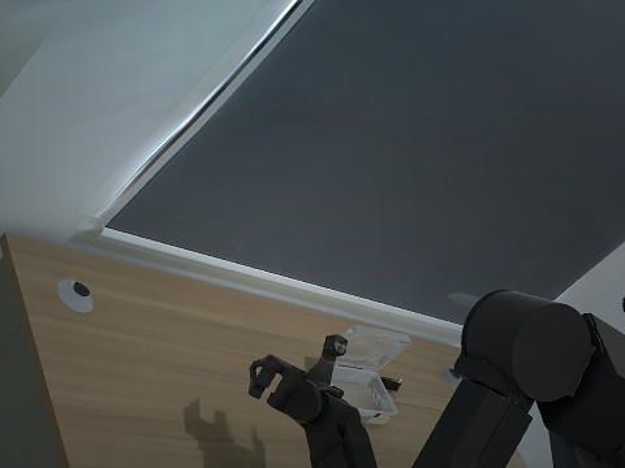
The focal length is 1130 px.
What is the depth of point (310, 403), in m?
1.578
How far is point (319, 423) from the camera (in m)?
1.555
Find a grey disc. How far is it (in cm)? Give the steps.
Location: (78, 295)
Edge pixels: (58, 287), (92, 304)
Span in pixels = sqrt((92 - 58)^2 + (304 - 287)^2) = 38 px
Real span: about 6.0 cm
Distance from the camera = focal length * real span / span in pixels = 1130 * 6.0 / 38 = 178.4 cm
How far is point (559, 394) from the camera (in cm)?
135.8
